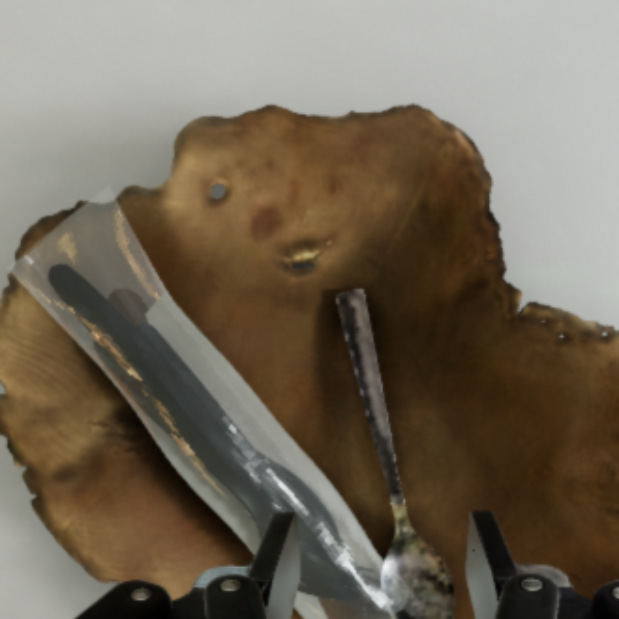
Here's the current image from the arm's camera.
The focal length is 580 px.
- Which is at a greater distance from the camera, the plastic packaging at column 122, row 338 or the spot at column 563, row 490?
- The spot at column 563, row 490
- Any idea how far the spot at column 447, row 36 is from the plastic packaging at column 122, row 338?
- 8.4 in
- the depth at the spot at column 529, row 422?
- 9.2 in
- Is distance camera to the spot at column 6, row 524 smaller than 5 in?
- No
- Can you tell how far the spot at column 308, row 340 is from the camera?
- 10.0 in
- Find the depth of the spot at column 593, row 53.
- 10.7 in
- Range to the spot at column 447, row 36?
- 10.7 in
